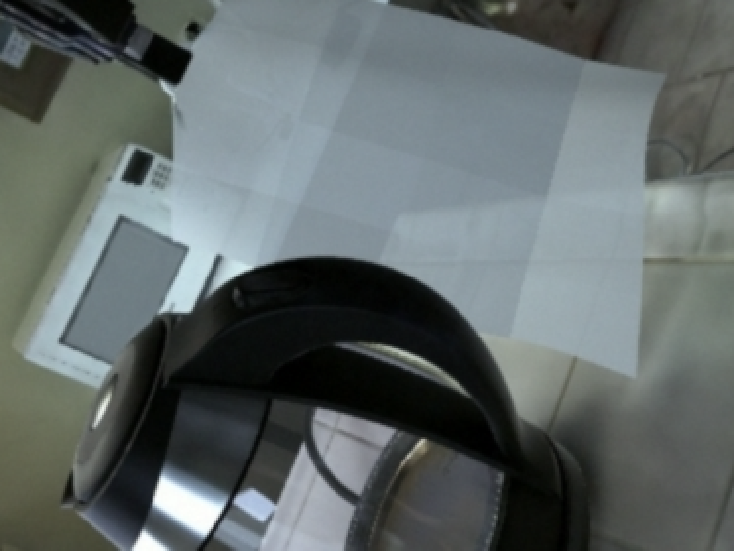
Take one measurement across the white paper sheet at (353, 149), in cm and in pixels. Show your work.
Physical span ≈ 28.3 cm
Opposite edges: (173, 104), (645, 224)
Span in the image = √((645 - 173)² + (224 - 104)²) = 487 px
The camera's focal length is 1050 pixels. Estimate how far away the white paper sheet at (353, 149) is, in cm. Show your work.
Depth = focal length × physical span / span in the image = 1050 × 28.3 / 487 = 61.0 cm
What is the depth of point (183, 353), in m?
0.47
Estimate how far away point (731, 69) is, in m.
2.30
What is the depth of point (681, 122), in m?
2.38
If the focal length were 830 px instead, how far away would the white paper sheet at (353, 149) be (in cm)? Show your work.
Depth = focal length × physical span / span in the image = 830 × 28.3 / 487 = 48.2 cm
